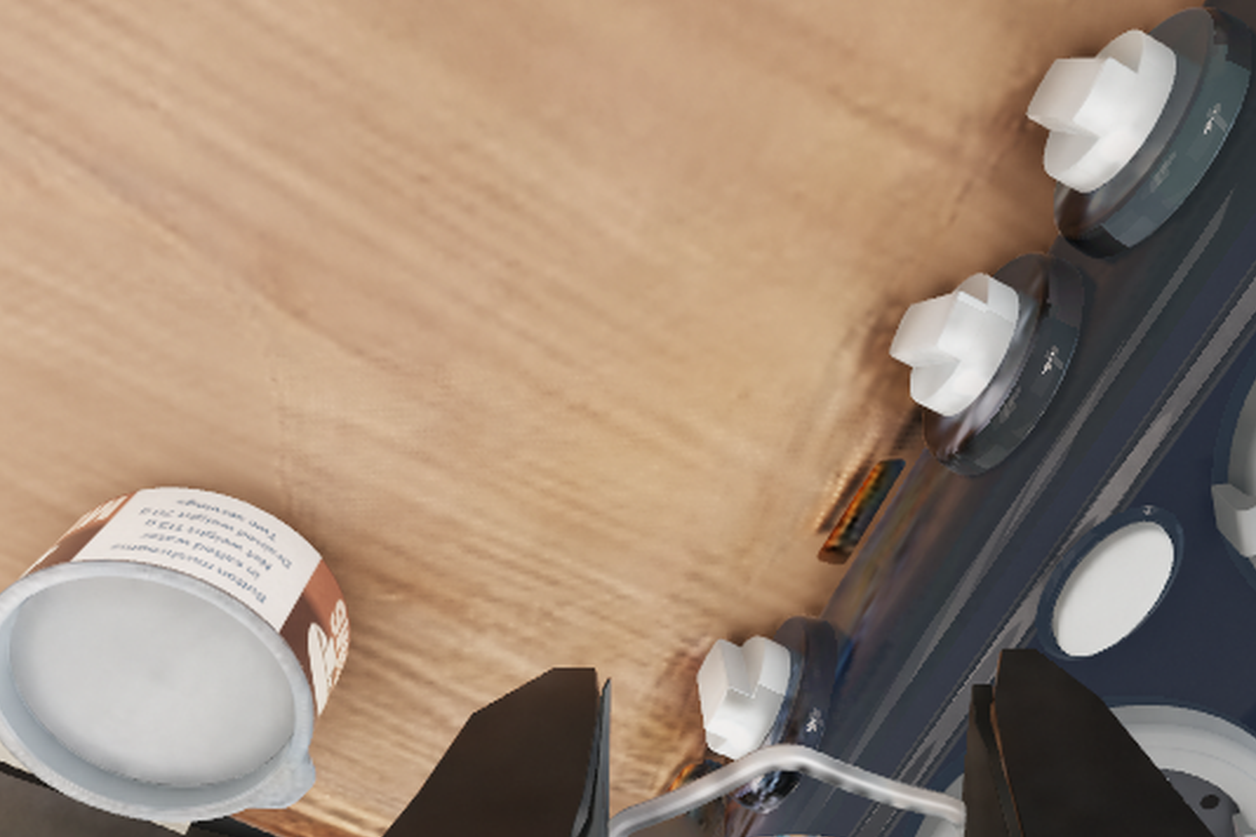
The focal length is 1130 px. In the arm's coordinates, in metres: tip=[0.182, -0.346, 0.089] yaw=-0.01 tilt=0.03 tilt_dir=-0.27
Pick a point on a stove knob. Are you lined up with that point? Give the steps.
Stove knob: at (1125, 83)
Where the gripper would land: (751, 321)
Gap right in the picture: about 0.060 m
Gap up in the picture: about 0.050 m
Picture right, in the arm's axes = (cos(yaw), sin(yaw)) = (cos(-0.01), sin(-0.01)) = (1.000, -0.010)
Picture up, in the arm's axes = (-sin(yaw), cos(yaw)) = (0.010, 1.000)
Move = gap right * picture right + gap up * picture up = 0.060 * (1.000, -0.010) + 0.050 * (0.010, 1.000) = (0.060, 0.049) m
Goal = tip + move = (0.182, -0.346) + (0.060, 0.049) = (0.242, -0.297) m
Length of the move = sqrt(0.060^2 + 0.049^2) = 0.077 m
Lined up (within 0.02 m)? 0.077 >= 0.02, so no
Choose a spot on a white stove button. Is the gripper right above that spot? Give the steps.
White stove button: at (1113, 586)
Where the gripper would land: (751, 321)
Gap right in the picture: about 0.064 m
Gap up in the picture: about -0.033 m
Picture right, in the arm's axes = (cos(yaw), sin(yaw)) = (cos(-0.01), sin(-0.01)) = (1.000, -0.010)
Picture up, in the arm's axes = (-sin(yaw), cos(yaw)) = (0.010, 1.000)
Move = gap right * picture right + gap up * picture up = 0.064 * (1.000, -0.010) + (-0.033) * (0.010, 1.000) = (0.064, -0.034) m
Goal = tip + move = (0.182, -0.346) + (0.064, -0.034) = (0.246, -0.380) m
Length of the move = sqrt(0.064^2 + (-0.034)^2) = 0.072 m
Lined up (within 0.02 m)? 0.072 >= 0.02, so no
